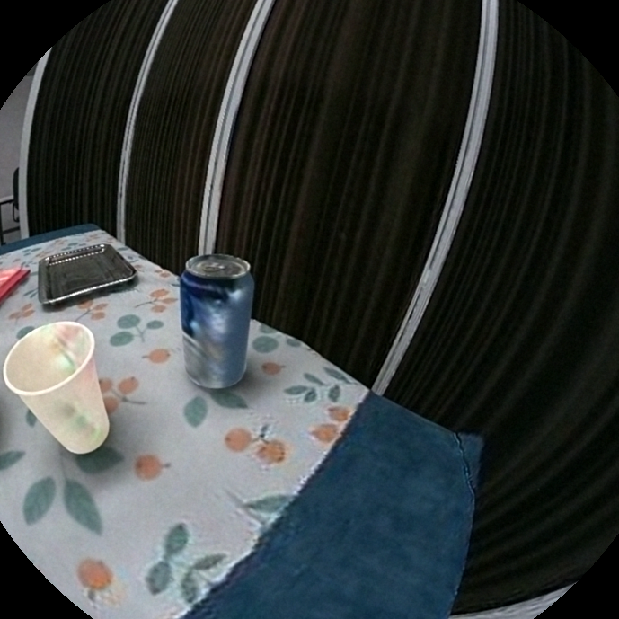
Input: The cup near (61,389) is how far from the camera?
Output: I'd estimate 0.096 metres.
Input: Determine the additional camera distance of the silver metal tray near (97,273) over the blue drink can near (225,314).
Output: That's about 0.176 metres.
Input: Does the camera see the red calendar near (23,275) from a shorter distance than point (185,518)? Reply YES or NO.
Output: NO.
Input: Depth order question: does point (447,322) come after point (465,409) going away from the camera? Reply YES or NO.
Output: YES.
Input: Need the farther of point (388,460) and point (176,366) from the camera.
Output: Point (176,366), by depth.
Input: Give an estimate of the distance between the cup near (61,389) and the red calendar near (23,275).
Output: I'd say 0.466 metres.
Input: camera to point (486,305) distance pls
Output: Its depth is about 0.245 metres.
